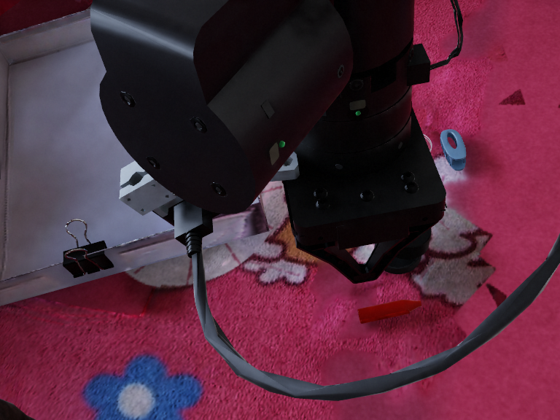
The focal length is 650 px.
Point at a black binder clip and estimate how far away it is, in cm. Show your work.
Location: (93, 261)
Edges: (75, 218), (90, 273)
Size in pixels = √((90 − 75)² + (273 − 218)²) = 57 px
Physical size ≈ 4.2 cm
Depth = focal length × physical size / size in pixels = 650 × 4.2 / 57 = 47.9 cm
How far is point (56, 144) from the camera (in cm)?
56.2
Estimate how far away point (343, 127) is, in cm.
26.2
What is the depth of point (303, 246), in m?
0.308
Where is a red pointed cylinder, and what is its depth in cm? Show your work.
Location: (401, 305)
Edges: (358, 316), (421, 303)
Size in pixels = √((421 − 358)² + (316 − 303)²) = 64 px
Physical size ≈ 4.0 cm
Depth = focal length × physical size / size in pixels = 650 × 4.0 / 64 = 40.6 cm
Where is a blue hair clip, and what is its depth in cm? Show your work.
Location: (454, 155)
Edges: (444, 153), (465, 145)
Size in pixels = √((465 − 444)² + (153 − 145)²) = 22 px
Physical size ≈ 1.6 cm
Depth = focal length × physical size / size in pixels = 650 × 1.6 / 22 = 47.3 cm
